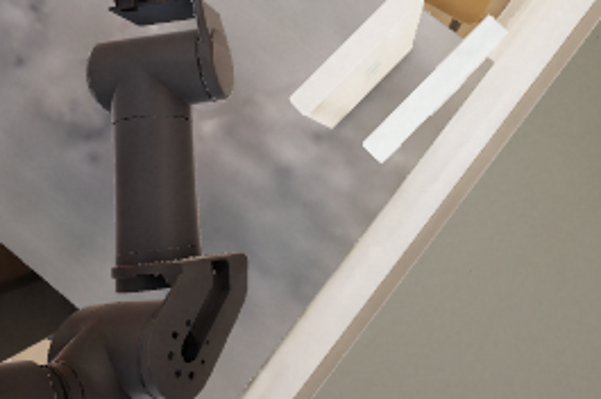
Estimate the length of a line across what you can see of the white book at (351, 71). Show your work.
Real span: about 14.6 cm
Edge pixels: (308, 115), (423, 0)
Apparent span = sqrt((423 - 308)^2 + (115 - 0)^2) = 163 px
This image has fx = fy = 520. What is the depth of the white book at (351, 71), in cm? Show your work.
Depth = focal length * real span / apparent span = 520 * 14.6 / 163 = 46.6 cm
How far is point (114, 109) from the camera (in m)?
0.49
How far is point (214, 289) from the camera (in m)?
0.45
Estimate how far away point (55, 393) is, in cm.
35.0
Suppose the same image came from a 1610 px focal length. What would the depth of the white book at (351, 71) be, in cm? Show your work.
Depth = focal length * real span / apparent span = 1610 * 14.6 / 163 = 144.2 cm
